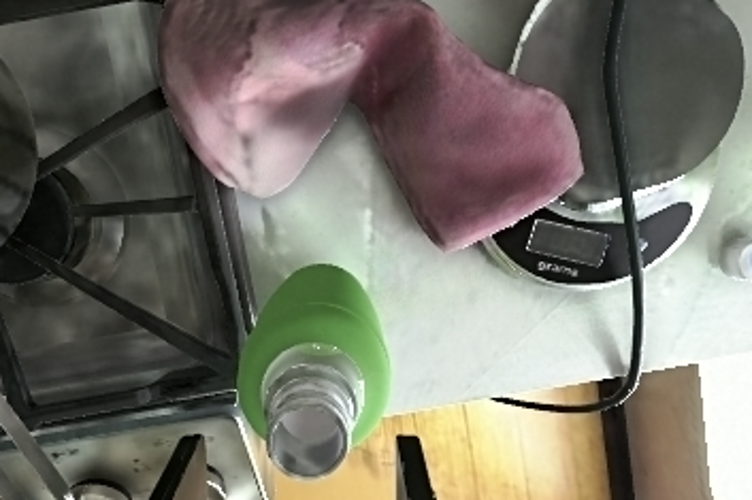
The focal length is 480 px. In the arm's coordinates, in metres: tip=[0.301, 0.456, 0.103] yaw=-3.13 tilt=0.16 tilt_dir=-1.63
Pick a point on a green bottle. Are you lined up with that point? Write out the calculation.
Green bottle: at (292, 375)
Where the gripper would land: (320, 312)
Offset right in the picture ≈ -0.005 m
Offset up in the picture ≈ 0.014 m, ignoring height (the point only appears below the landing spot because of the viewpoint)
Picture right, in the arm's axes = (cos(yaw), sin(yaw)) = (cos(-3.13), sin(-3.13)) = (-1.000, -0.012)
Picture up, in the arm's axes = (-sin(yaw), cos(yaw)) = (0.012, -1.000)
Move = offset right * picture right + offset up * picture up = -0.005 * (-1.000, -0.012) + 0.014 * (0.012, -1.000) = (0.005, -0.014) m
Target = tip + move = (0.301, 0.456) + (0.005, -0.014) = (0.306, 0.442) m
Distance to move = sqrt(0.005^2 + (-0.014)^2) = 0.015 m
Lined up (within 0.02 m)? 0.015 < 0.02, so yes
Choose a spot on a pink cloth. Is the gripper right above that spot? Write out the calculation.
Pink cloth: at (235, 92)
Where the gripper would land: (320, 312)
Offset right in the picture ≈ -0.044 m
Offset up in the picture ≈ 0.137 m
Picture right, in the arm's axes = (cos(yaw), sin(yaw)) = (cos(-3.13), sin(-3.13)) = (-1.000, -0.012)
Picture up, in the arm's axes = (-sin(yaw), cos(yaw)) = (0.012, -1.000)
Move = offset right * picture right + offset up * picture up = -0.044 * (-1.000, -0.012) + 0.137 * (0.012, -1.000) = (0.046, -0.136) m
Target = tip + move = (0.301, 0.456) + (0.046, -0.136) = (0.347, 0.320) m
Distance to move = sqrt(0.046^2 + (-0.136)^2) = 0.144 m
Lined up (within 0.02 m)? 0.144 >= 0.02, so no
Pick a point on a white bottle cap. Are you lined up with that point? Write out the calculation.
White bottle cap: at (738, 252)
Where the gripper would land: (320, 312)
Offset right in the picture ≈ 0.292 m
Offset up in the picture ≈ 0.043 m
Picture right, in the arm's axes = (cos(yaw), sin(yaw)) = (cos(-3.13), sin(-3.13)) = (-1.000, -0.012)
Picture up, in the arm's axes = (-sin(yaw), cos(yaw)) = (0.012, -1.000)
Move = offset right * picture right + offset up * picture up = 0.292 * (-1.000, -0.012) + 0.043 * (0.012, -1.000) = (-0.291, -0.047) m
Target = tip + move = (0.301, 0.456) + (-0.291, -0.047) = (0.010, 0.409) m
Distance to move = sqrt((-0.291)^2 + (-0.047)^2) = 0.295 m
Lined up (within 0.02 m)? 0.295 >= 0.02, so no
